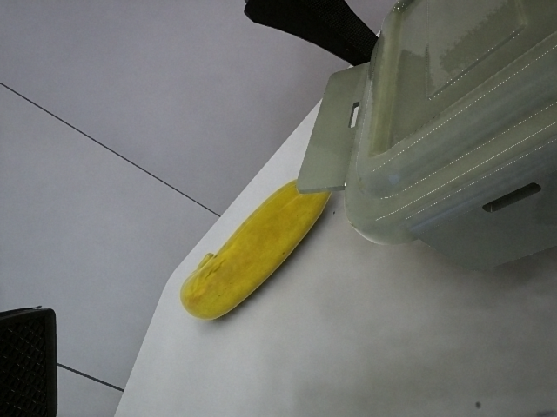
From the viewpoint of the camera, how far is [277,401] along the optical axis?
19.4 cm

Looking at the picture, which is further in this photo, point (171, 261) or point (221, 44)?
point (171, 261)

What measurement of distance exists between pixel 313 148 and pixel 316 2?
79 millimetres

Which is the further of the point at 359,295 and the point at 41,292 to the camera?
the point at 41,292

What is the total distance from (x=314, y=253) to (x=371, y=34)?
12.9 centimetres

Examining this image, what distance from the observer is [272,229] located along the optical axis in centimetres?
25.3

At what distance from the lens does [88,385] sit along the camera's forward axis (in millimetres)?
442

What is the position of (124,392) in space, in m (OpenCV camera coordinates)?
(-0.175, 0.210, 0.446)

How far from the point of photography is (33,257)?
504mm

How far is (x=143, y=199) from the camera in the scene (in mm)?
712

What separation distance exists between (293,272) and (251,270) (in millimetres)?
31

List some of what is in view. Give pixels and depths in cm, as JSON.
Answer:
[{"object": "yellow banana", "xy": [262, 227], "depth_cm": 25.6}]

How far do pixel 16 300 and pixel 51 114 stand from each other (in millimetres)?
392

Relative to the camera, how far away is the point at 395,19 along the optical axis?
0.162 m

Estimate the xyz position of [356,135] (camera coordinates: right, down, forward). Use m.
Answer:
(0.028, -0.026, 0.140)

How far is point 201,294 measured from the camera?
0.961ft

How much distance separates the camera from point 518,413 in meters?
0.103

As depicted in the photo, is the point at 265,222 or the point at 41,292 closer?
the point at 265,222
